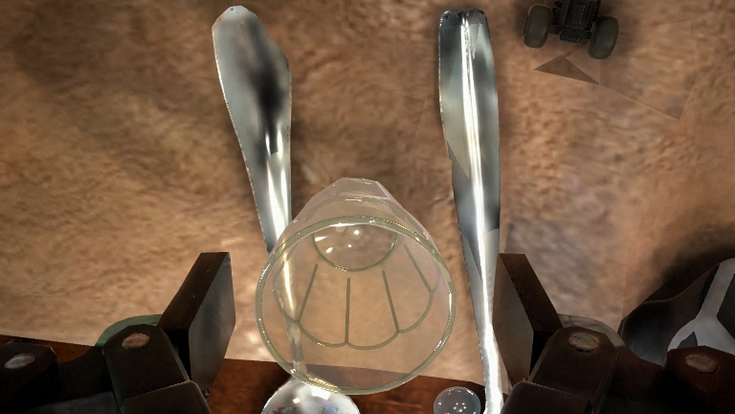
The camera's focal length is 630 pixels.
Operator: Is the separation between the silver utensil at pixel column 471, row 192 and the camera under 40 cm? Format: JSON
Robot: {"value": true}
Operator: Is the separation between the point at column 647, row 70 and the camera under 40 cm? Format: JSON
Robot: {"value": true}
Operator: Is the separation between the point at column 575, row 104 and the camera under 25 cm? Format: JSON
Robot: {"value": true}
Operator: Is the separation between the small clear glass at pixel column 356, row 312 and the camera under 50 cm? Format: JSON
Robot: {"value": true}
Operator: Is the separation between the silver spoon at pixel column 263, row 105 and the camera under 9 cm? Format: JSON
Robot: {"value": false}
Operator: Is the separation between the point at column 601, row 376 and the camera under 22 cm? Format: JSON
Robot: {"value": true}
